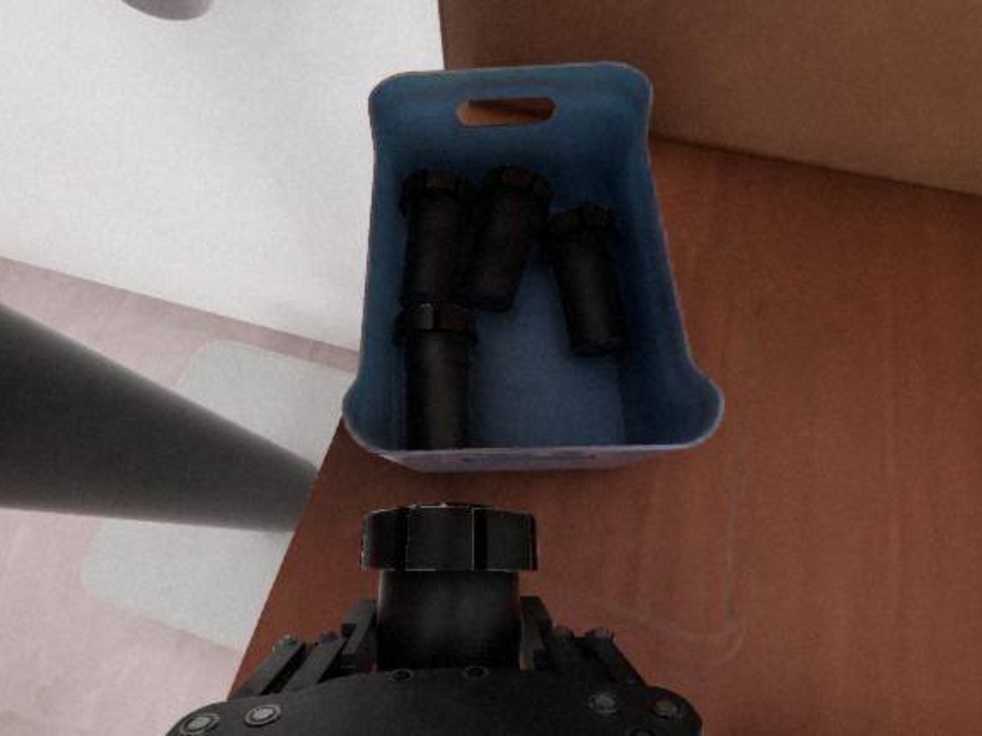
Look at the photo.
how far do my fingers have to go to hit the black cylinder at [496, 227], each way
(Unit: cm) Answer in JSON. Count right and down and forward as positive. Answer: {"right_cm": 2.6, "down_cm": -19.8, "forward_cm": 14.3}
